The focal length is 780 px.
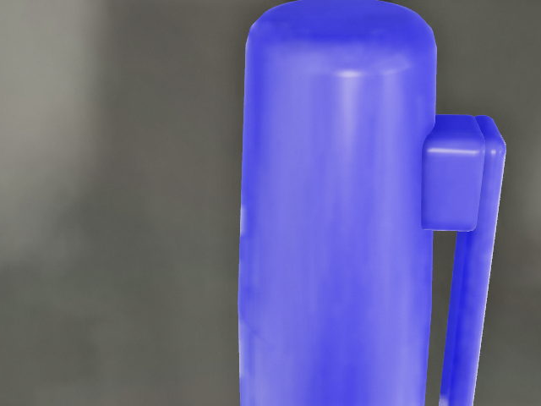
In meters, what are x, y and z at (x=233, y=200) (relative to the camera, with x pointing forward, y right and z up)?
(0.113, -0.005, 0.000)

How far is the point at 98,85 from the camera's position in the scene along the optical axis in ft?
0.349

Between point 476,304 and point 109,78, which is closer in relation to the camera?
point 476,304

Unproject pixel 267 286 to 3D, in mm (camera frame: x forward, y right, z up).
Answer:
(62, 0, -7)

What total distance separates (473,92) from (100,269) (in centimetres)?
6.2

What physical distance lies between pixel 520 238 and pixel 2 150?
7.6 centimetres

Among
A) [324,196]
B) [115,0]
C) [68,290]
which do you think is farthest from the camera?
[68,290]

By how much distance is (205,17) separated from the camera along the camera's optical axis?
0.101m

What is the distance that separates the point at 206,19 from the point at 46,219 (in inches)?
1.58

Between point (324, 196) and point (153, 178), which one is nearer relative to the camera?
point (324, 196)

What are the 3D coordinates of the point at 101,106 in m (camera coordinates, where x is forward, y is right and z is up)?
(0.108, -0.023, 0.013)

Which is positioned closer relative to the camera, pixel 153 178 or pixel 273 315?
pixel 273 315

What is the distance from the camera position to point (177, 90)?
0.106 m

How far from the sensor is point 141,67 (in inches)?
4.12

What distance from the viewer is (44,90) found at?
0.107m

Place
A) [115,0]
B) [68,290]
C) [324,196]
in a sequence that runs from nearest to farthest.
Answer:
[324,196]
[115,0]
[68,290]

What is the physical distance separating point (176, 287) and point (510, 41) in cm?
6.1

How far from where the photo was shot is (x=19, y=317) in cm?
12.7

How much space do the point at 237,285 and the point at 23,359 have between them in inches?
1.58

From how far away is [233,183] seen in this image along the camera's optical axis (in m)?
0.112

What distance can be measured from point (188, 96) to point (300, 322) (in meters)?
0.053

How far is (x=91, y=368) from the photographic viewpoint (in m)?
0.131

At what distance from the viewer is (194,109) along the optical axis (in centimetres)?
10.7
